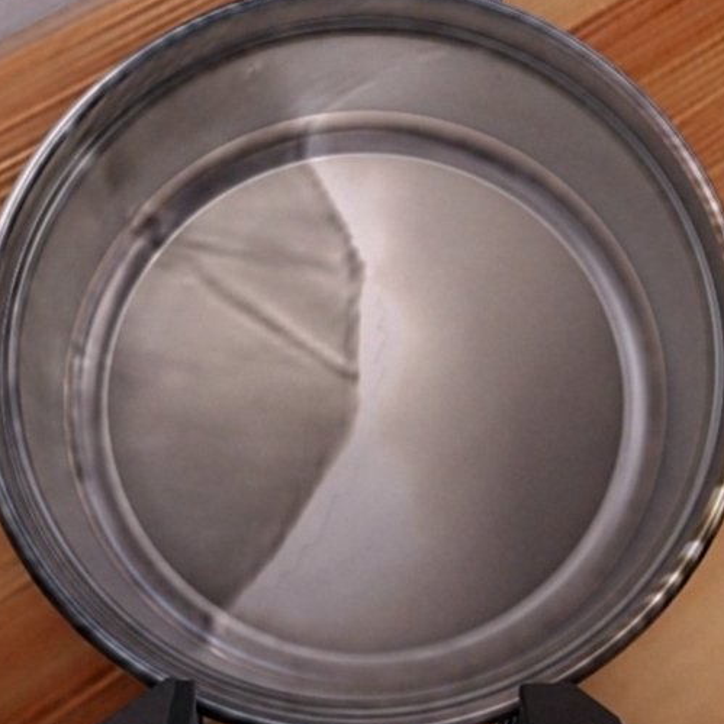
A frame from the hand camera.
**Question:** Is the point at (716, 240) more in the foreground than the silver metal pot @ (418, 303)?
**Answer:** yes

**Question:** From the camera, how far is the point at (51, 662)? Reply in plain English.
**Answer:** The depth is 15.5 cm.

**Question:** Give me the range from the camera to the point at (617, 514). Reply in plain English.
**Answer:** Roughly 15.1 cm.

